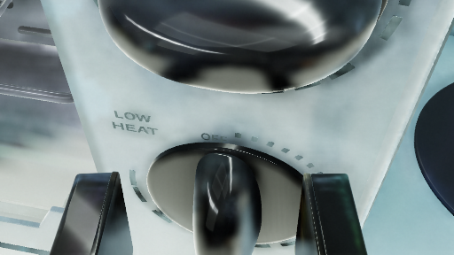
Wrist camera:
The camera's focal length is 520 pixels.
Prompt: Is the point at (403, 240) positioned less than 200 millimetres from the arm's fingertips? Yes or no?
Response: Yes

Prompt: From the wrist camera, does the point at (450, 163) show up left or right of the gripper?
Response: Right

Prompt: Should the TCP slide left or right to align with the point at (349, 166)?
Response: Right

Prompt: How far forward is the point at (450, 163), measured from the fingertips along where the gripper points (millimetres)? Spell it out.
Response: Sixty-three millimetres

